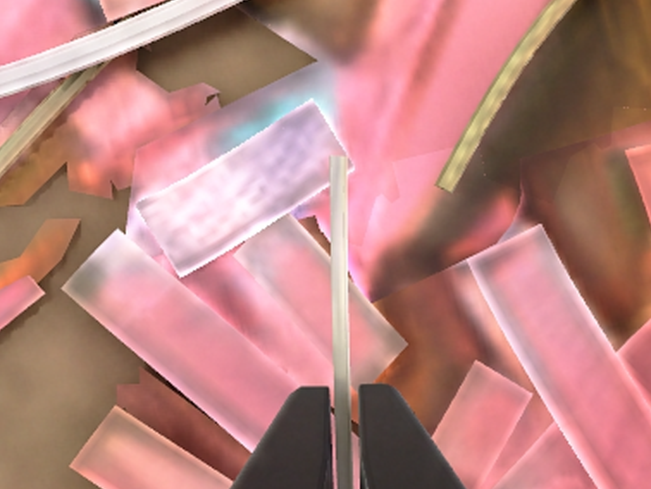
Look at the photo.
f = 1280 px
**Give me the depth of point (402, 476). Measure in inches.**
3.4 in

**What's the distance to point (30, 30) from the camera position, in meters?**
0.208 m

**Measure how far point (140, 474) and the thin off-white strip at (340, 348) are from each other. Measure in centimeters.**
9.1 cm

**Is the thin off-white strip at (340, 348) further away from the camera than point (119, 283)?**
No

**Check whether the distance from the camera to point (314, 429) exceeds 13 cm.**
No

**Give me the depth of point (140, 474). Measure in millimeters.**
195 mm

